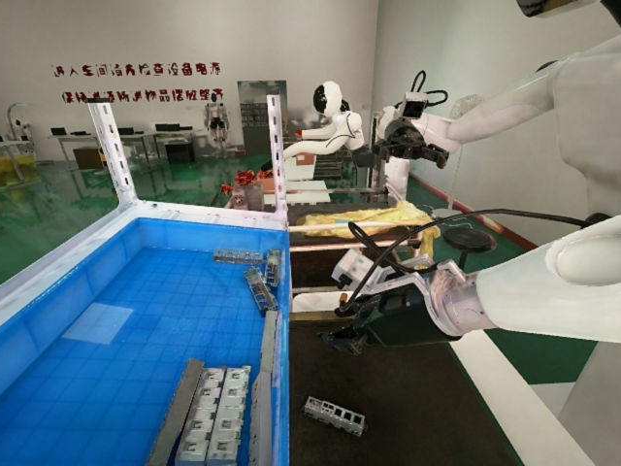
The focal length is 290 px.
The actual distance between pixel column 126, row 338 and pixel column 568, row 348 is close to 217.3 centimetres.
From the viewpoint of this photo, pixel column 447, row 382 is 69.3 centimetres away.
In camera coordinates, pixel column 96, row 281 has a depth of 50.5 centimetres.
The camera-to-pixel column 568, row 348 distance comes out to 166.0 centimetres.
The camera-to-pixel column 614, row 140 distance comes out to 50.9 centimetres.
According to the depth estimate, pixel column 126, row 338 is 43.7 centimetres from the camera.
